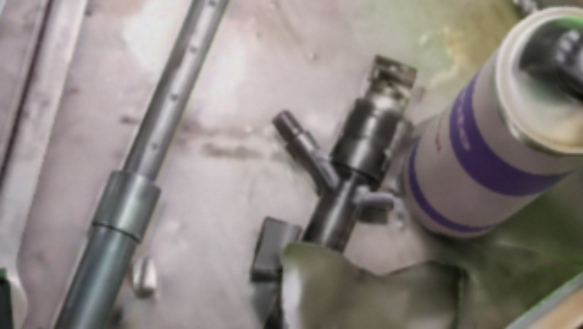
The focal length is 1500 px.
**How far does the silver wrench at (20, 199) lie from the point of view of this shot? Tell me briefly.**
That's 0.798 metres.

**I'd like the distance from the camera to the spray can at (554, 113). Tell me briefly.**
Roughly 0.631 metres.

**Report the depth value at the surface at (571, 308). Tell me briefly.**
Depth: 0.725 metres.

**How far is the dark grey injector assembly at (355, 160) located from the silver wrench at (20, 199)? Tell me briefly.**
Somewhere around 0.180 metres.

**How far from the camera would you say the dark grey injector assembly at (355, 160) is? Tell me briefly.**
Somewhere near 0.803 metres.

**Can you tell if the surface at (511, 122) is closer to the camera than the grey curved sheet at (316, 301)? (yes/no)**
Yes

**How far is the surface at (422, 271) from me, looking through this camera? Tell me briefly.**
The surface at (422, 271) sits about 0.811 metres away.

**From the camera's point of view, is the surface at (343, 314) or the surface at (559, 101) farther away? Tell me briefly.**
The surface at (343, 314) is farther.

